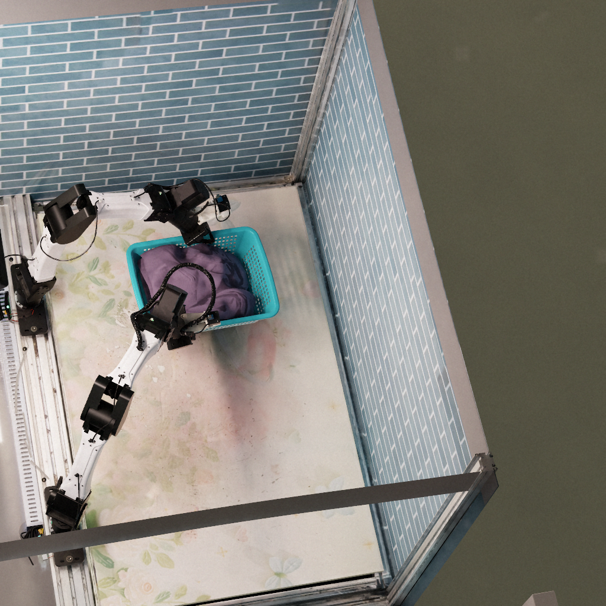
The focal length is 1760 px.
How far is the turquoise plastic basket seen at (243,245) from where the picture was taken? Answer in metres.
4.5

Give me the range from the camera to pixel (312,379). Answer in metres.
4.5

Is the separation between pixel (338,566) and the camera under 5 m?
yes

